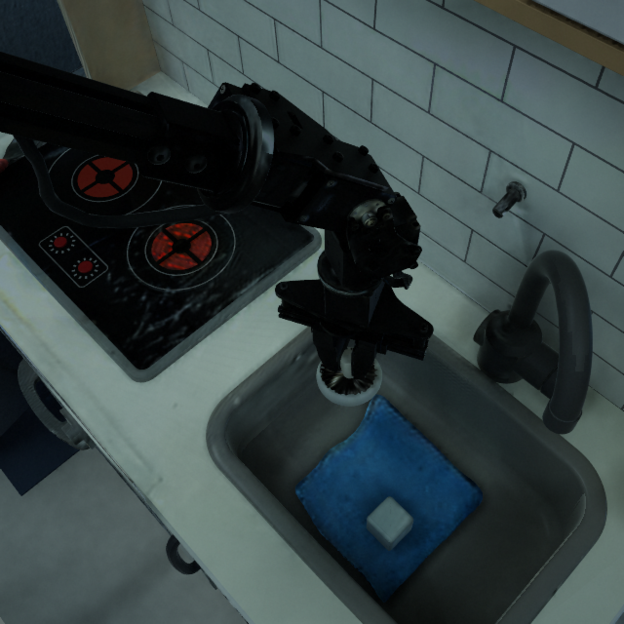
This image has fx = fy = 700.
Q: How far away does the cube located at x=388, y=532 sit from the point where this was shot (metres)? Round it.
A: 0.48
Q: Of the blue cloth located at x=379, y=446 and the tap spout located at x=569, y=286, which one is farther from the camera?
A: blue cloth
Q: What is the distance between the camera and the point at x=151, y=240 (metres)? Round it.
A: 0.59
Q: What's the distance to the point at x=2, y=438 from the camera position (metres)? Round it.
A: 1.07
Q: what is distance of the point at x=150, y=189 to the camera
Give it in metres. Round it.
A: 0.62
